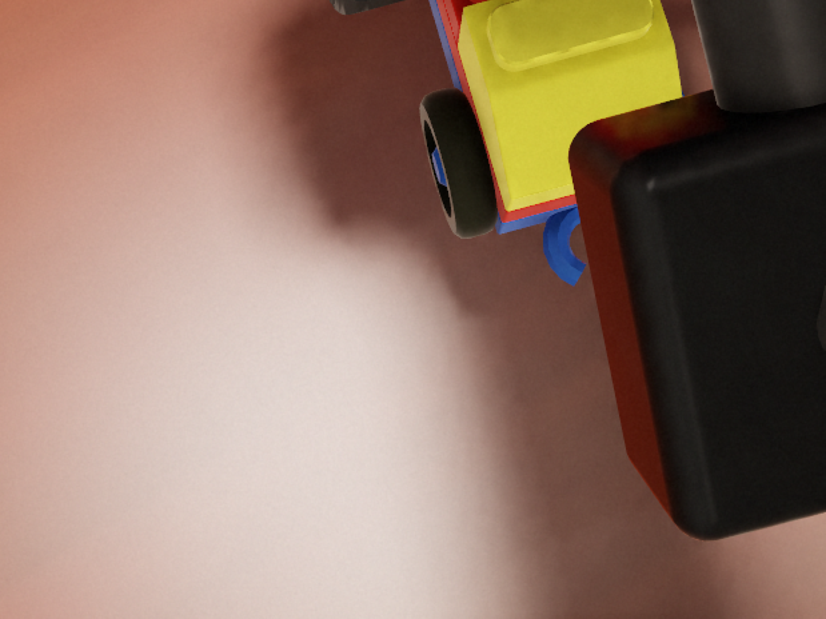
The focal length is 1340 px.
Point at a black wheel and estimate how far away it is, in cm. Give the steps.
Location: (470, 188)
Endpoints: (440, 89), (477, 235)
Size in pixels = √((477 − 440)² + (235 − 89)²) = 151 px
Actual size ≈ 2.8 cm
Distance from the camera = focal length × actual size ÷ size in pixels = 1340 × 2.8 ÷ 151 = 24.8 cm
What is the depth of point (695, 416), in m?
0.130
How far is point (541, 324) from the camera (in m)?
0.344
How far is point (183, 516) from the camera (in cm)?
34.3
